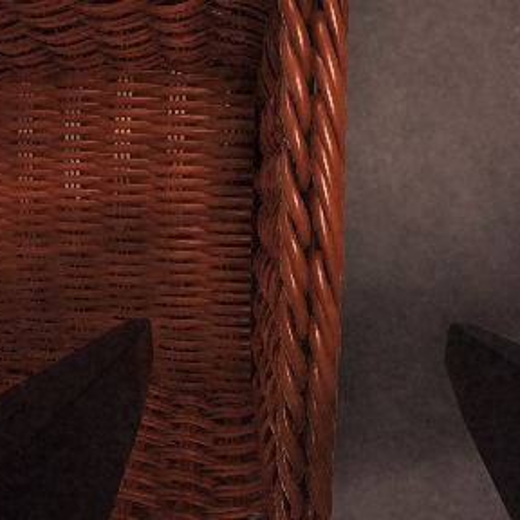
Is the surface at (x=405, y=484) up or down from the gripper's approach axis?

down

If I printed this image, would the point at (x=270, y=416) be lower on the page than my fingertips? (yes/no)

yes

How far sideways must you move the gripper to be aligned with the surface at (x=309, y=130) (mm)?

right: 3

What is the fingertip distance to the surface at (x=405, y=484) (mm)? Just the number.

116

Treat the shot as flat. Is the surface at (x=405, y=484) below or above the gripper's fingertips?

below

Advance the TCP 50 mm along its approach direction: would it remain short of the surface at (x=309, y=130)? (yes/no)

no

